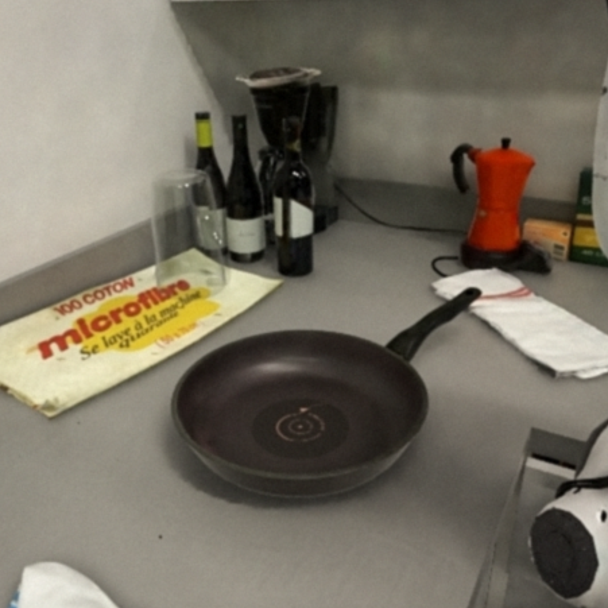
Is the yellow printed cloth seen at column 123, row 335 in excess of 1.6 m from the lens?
no
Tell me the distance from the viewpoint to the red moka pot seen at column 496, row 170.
around 1.136 m
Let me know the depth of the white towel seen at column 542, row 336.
around 0.976 m
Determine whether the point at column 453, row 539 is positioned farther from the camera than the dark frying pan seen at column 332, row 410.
no
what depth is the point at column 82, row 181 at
around 1.094 m
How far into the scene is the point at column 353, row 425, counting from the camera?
around 0.791 m
